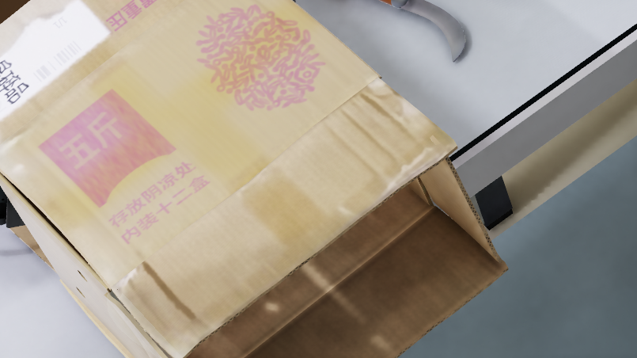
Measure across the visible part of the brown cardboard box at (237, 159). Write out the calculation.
Physical span: about 34.2 cm
Endpoints: (72, 297), (360, 58)
Span in the image = sqrt((360 - 72)^2 + (297 - 58)^2) = 374 px
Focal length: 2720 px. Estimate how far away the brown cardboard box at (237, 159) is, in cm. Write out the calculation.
Distance from the camera = focal length * physical span / span in the image = 2720 * 34.2 / 374 = 248.7 cm
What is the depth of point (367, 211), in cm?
222.1
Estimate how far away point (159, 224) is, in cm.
226.0
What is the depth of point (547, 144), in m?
3.463
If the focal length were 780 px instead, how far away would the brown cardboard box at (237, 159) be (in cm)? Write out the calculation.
Distance from the camera = focal length * physical span / span in the image = 780 * 34.2 / 374 = 71.3 cm
